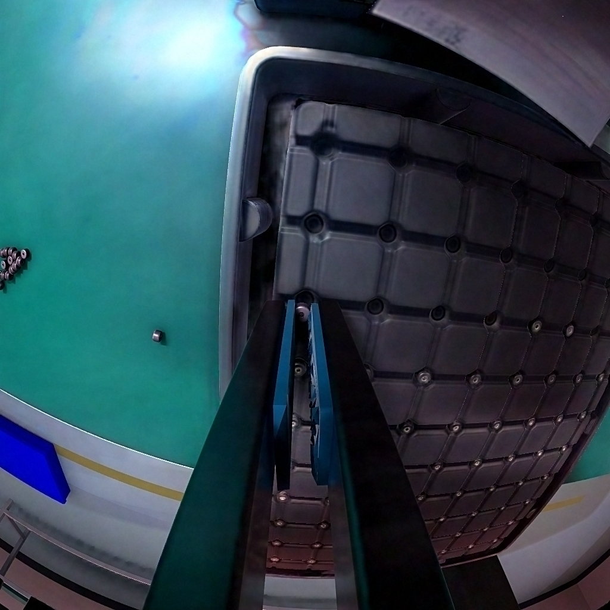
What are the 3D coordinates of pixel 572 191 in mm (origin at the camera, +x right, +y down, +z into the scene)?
(104, -44, 86)

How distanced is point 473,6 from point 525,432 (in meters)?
0.177

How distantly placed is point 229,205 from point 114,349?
110 mm

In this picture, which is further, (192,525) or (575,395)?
(575,395)

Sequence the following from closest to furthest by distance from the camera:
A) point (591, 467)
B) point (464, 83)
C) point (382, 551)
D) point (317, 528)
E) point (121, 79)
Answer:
point (382, 551) → point (464, 83) → point (121, 79) → point (317, 528) → point (591, 467)

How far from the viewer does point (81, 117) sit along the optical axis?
10.7cm

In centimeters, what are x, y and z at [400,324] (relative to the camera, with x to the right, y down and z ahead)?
(3.2, 0.7, 10.3)

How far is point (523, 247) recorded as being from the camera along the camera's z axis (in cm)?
9.4

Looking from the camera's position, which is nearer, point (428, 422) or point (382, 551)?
point (382, 551)

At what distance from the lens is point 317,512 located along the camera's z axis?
5.32 inches

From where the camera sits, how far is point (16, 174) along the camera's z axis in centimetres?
11.2

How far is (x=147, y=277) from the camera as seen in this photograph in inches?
5.24

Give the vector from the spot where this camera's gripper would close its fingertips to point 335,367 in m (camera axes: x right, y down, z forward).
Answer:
(0.007, 0.003, -0.041)

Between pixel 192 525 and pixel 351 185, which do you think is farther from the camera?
pixel 351 185

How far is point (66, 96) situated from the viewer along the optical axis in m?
0.102

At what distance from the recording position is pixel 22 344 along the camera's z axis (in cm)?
14.5

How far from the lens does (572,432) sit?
0.414ft

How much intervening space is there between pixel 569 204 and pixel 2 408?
2017 mm

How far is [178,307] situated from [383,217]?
0.098m

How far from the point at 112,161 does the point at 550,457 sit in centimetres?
28.1

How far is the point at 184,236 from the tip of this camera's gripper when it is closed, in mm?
70

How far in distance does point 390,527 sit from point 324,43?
15.3 cm

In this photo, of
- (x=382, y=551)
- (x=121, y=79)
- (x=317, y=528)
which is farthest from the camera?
(x=317, y=528)

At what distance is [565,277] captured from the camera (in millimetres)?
98

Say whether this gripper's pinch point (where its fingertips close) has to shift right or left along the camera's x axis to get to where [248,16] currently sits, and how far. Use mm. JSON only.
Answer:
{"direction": "left", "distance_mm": 23}

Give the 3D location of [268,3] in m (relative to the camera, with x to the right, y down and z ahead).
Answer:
(-0.015, -0.123, 0.087)

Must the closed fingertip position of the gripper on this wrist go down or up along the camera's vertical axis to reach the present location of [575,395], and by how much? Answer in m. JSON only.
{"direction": "down", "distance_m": 0.039}
